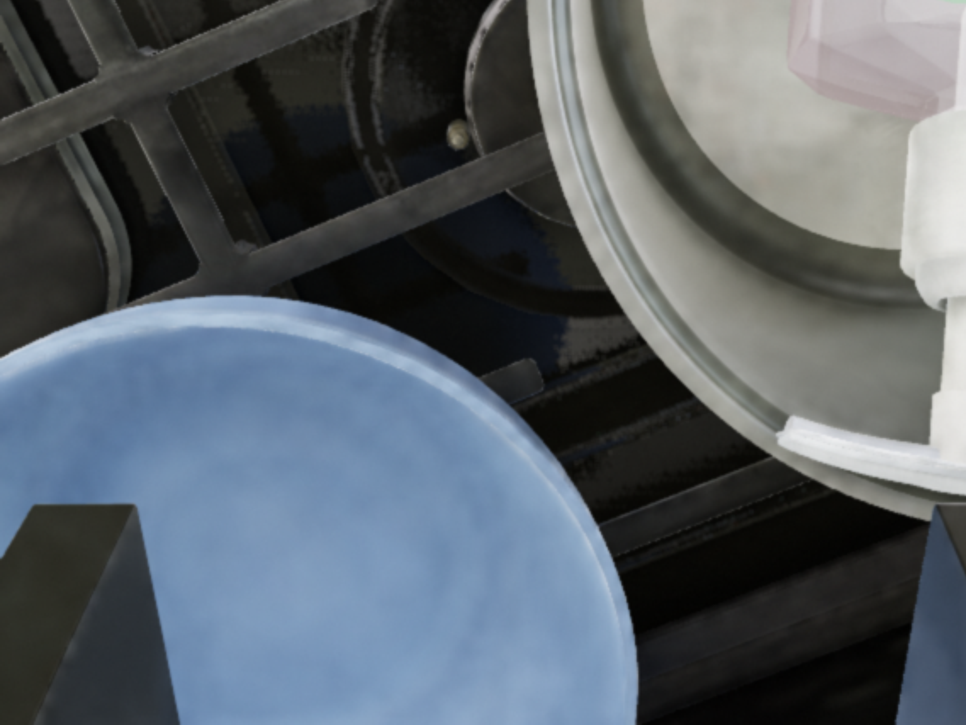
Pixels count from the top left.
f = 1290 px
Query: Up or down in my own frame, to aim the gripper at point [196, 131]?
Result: down
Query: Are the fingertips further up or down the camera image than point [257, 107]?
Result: Down.
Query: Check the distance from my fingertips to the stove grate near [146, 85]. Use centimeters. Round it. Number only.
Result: 23
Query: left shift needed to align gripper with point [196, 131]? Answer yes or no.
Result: Yes.
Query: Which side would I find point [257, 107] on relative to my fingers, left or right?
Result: left
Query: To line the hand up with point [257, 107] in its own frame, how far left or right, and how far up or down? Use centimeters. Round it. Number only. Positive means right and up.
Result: (-8, -6)
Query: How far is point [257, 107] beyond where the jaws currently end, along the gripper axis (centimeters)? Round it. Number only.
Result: 27
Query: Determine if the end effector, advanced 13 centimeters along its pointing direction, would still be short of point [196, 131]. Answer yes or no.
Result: Yes.
